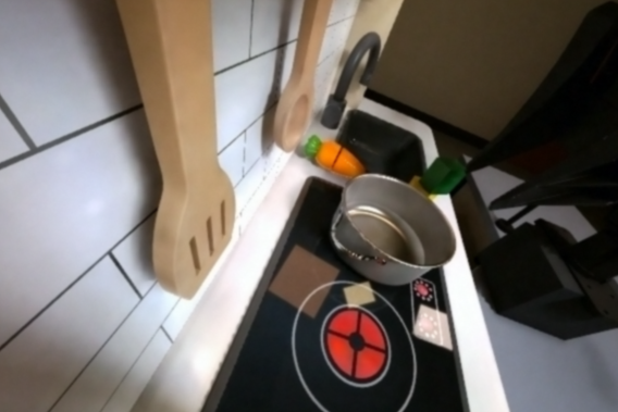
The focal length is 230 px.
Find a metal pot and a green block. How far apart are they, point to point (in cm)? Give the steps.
Metal pot: pixel (385, 249), depth ≈ 26.0 cm
Green block: pixel (436, 176), depth ≈ 28.3 cm
Difference in the image plane ≈ 11.3 cm
Depth difference = 28.3 - 26.0 = 2.3 cm
Straight-line distance = √(difference in the image plane² + depth difference²) = √(11.3² + 2.3²) = 11.5 cm
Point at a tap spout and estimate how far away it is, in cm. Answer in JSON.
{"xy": [354, 59], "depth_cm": 35.3}
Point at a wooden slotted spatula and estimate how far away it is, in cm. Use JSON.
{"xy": [174, 19], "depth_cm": 3.8}
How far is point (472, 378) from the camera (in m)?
0.20
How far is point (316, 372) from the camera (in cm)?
16.3
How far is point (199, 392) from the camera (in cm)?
14.1
